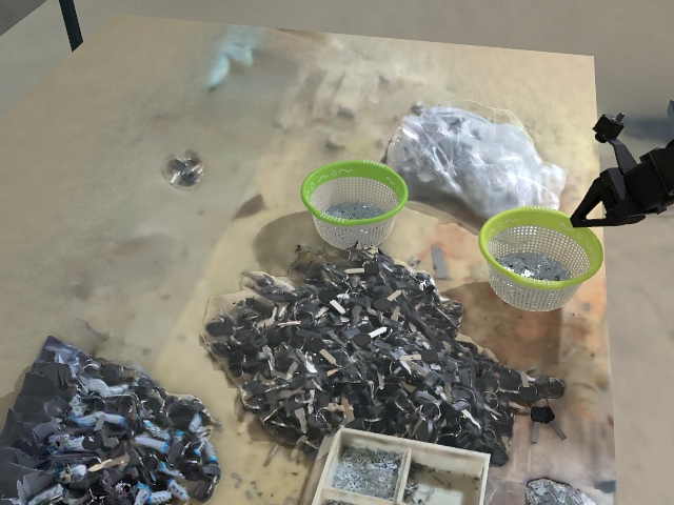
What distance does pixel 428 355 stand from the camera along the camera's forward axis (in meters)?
0.896

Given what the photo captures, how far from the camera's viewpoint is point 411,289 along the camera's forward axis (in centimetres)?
102.5

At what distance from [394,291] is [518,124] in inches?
18.84

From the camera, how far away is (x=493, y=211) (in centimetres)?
117.5

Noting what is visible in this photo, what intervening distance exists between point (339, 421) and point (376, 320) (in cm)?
14.1

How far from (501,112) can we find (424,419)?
0.674 m

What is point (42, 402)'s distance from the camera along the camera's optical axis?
87.5 centimetres

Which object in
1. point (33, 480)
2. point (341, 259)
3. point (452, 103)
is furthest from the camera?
point (452, 103)

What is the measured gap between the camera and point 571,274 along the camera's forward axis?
104.3 centimetres

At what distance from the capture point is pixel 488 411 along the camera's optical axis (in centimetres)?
88.5

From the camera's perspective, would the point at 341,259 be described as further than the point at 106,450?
Yes

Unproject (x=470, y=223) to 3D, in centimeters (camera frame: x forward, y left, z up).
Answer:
(116.6, -20.5, 4.5)

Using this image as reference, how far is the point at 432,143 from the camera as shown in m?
1.305

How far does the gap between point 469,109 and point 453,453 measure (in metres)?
0.743

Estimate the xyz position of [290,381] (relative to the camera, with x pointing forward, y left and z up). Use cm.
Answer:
(89.8, 5.6, -15.3)

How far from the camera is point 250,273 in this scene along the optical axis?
108.6cm

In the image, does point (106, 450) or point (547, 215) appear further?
point (547, 215)
